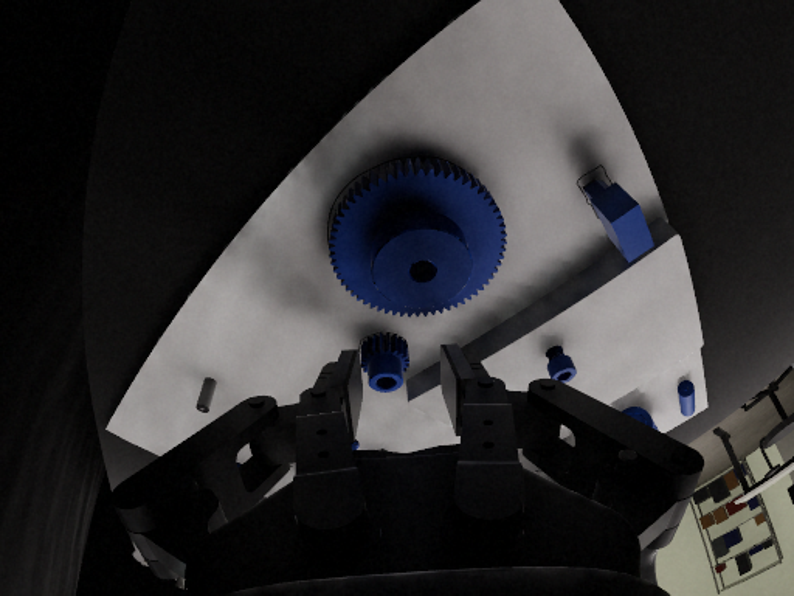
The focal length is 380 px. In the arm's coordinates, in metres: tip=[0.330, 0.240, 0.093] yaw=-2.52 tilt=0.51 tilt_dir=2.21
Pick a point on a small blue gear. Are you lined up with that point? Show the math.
Small blue gear: at (382, 371)
Spot straight below the gripper: (397, 328)
Offset right in the image ≈ -0.008 m
Offset up in the image ≈ -0.006 m
Image right, in the arm's axes = (cos(yaw), sin(yaw)) = (cos(-2.52), sin(-2.52)) = (-0.813, -0.582)
Image up, in the arm's axes = (-sin(yaw), cos(yaw)) = (0.582, -0.813)
Move = offset right * image right + offset up * image up = -0.008 * (-0.813, -0.582) + (-0.006) * (0.582, -0.813) = (0.003, 0.010) m
New position = tip + move = (0.330, 0.240) + (0.003, 0.010) = (0.333, 0.250) m
Length of the move = sqrt(0.003^2 + 0.010^2) = 0.010 m
Lined up (within 0.02 m)? 0.010 < 0.02, so yes
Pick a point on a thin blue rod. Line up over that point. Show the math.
Thin blue rod: at (686, 410)
Spot straight below the gripper: (397, 328)
Offset right in the image ≈ 0.229 m
Offset up in the image ≈ -0.113 m
Image right, in the arm's axes = (cos(yaw), sin(yaw)) = (cos(-2.52), sin(-2.52)) = (-0.813, -0.582)
Image up, in the arm's axes = (-sin(yaw), cos(yaw)) = (0.582, -0.813)
Move = offset right * image right + offset up * image up = 0.229 * (-0.813, -0.582) + (-0.113) * (0.582, -0.813) = (-0.252, -0.041) m
New position = tip + move = (0.330, 0.240) + (-0.252, -0.041) = (0.078, 0.199) m
Length of the move = sqrt((-0.252)^2 + (-0.041)^2) = 0.255 m
Lined up before the move (within 0.02 m)? 0.255 >= 0.02, so no
